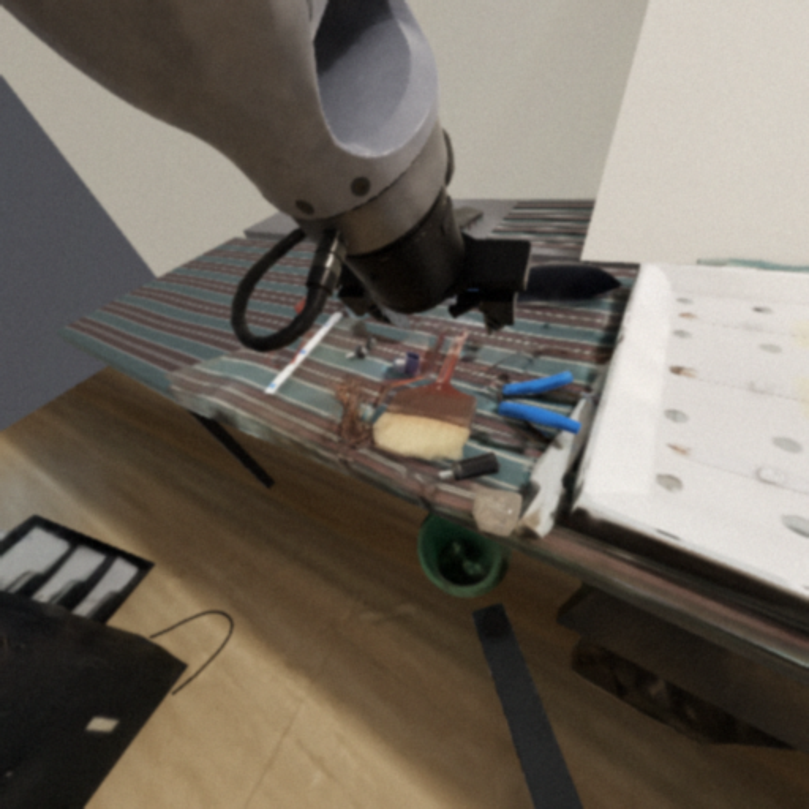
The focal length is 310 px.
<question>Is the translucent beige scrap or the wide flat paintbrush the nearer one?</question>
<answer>the translucent beige scrap</answer>
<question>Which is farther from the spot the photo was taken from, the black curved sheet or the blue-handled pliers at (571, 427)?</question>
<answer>the black curved sheet</answer>
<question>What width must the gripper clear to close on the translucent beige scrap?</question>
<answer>~3.7 centimetres</answer>
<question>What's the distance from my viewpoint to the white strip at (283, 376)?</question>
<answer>~46.1 centimetres</answer>
